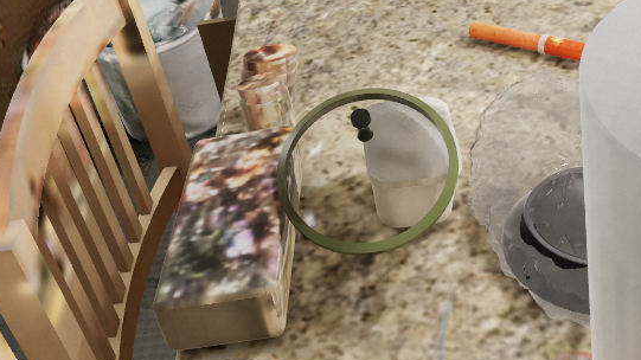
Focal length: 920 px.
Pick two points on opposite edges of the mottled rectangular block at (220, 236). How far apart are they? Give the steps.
Physical size: about 10.1 cm
Endpoints: (172, 231), (294, 245)
Apparent size = sqrt((294 - 172)^2 + (245 - 231)^2) = 123 px
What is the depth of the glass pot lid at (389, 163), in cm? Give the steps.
Physical size: about 14.7 cm
Endpoints: (280, 200), (454, 142)
Apparent size = sqrt((454 - 280)^2 + (200 - 142)^2) = 183 px
Depth = focal length * physical size / apparent size = 920 * 14.7 / 183 = 73.9 cm
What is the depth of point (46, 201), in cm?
90.2
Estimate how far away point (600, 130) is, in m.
0.400
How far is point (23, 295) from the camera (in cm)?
75.7
